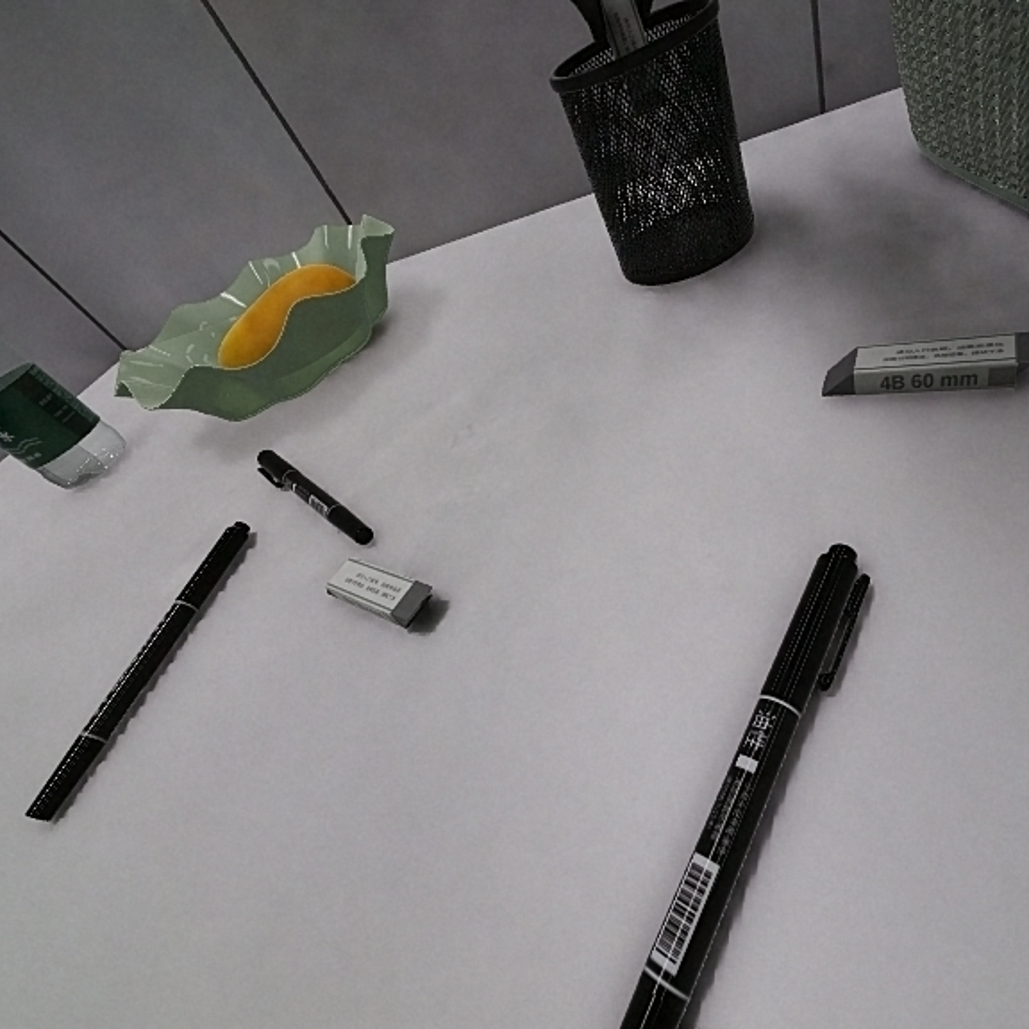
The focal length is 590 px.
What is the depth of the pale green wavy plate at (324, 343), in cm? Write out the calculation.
True span ≈ 18.1 cm
Edges: (145, 409), (387, 259)
Apparent span = √((387 − 145)² + (409 − 259)²) = 285 px
Distance from the camera = focal length × true span ÷ apparent span = 590 × 18.1 ÷ 285 = 37.5 cm
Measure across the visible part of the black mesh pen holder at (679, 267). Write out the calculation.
True span ≈ 7.6 cm
Edges: (588, 176), (735, 119)
Apparent span = √((735 − 588)² + (176 − 119)²) = 158 px
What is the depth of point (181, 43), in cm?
45.0
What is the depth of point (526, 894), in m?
0.144
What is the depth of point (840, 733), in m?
0.142
